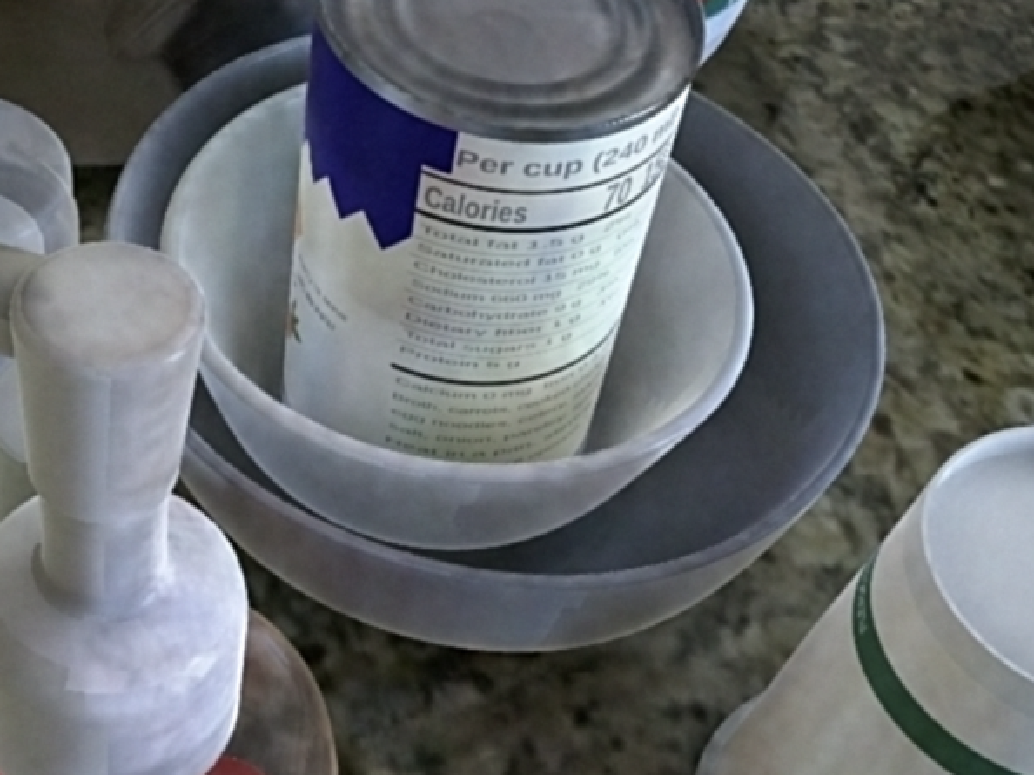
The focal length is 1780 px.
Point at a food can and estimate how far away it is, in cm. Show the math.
Pixel: (526, 190)
Opposite edges: (301, 157), (659, 186)
Apparent size = √((659 − 301)² + (186 − 157)²) = 359 px
Physical size ≈ 7.0 cm
Distance from the camera = focal length × physical size / apparent size = 1780 × 7.0 / 359 = 34.7 cm
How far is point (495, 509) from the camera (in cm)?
36.1
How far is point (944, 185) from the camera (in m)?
0.538
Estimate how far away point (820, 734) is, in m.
0.329
